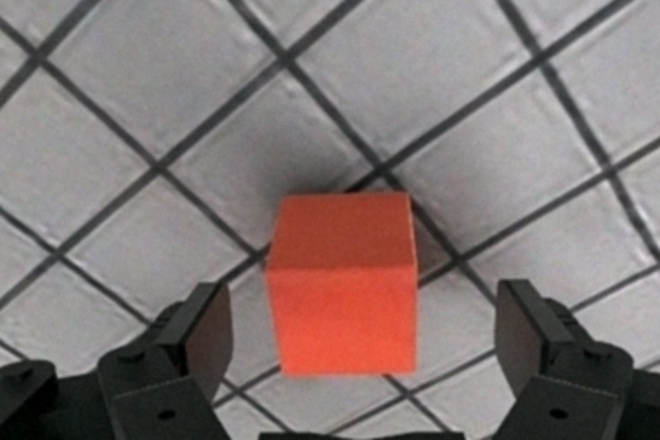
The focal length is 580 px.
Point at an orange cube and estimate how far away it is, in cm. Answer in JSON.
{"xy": [333, 319], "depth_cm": 14.1}
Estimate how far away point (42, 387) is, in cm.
10.0
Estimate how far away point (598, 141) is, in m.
0.150
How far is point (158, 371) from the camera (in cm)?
10.3
